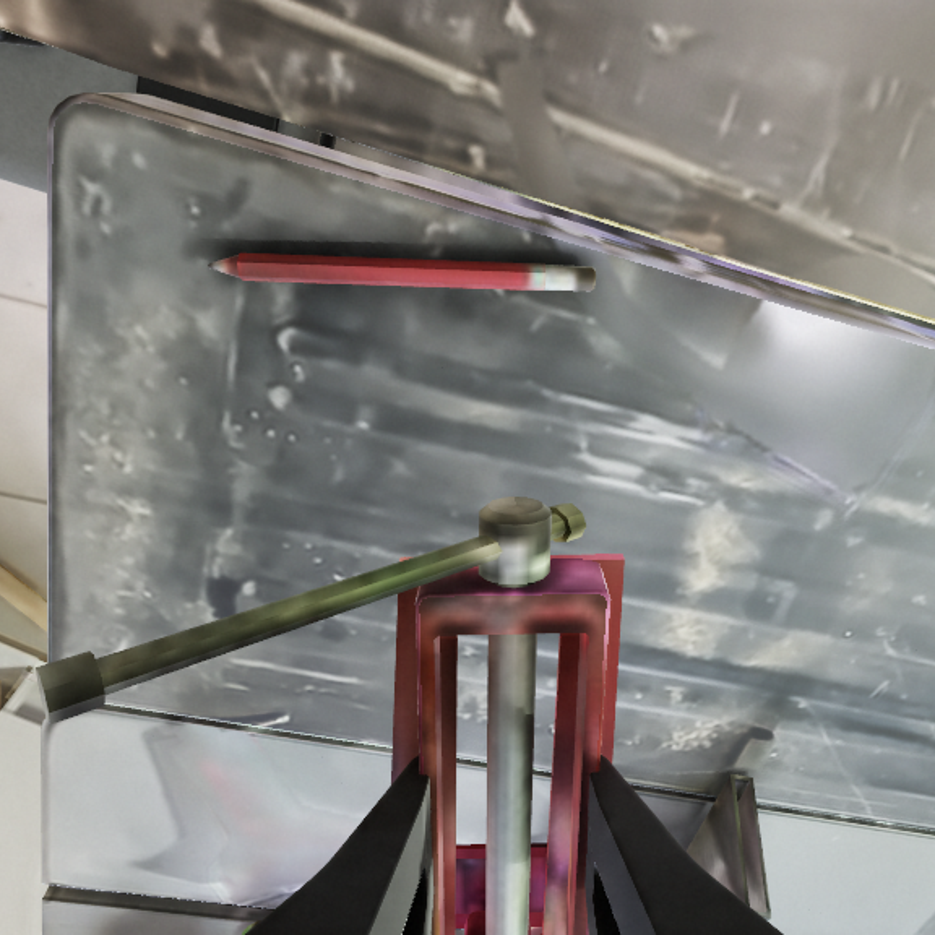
What planar nudge makes the fingers point straight at the red pencil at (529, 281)? A rough figure will do. Write numbers in words.
Answer: one centimetre right, then six centimetres up
Depth reading at the red pencil? A rough figure will do. Write numbers in words.
Answer: twenty-three centimetres
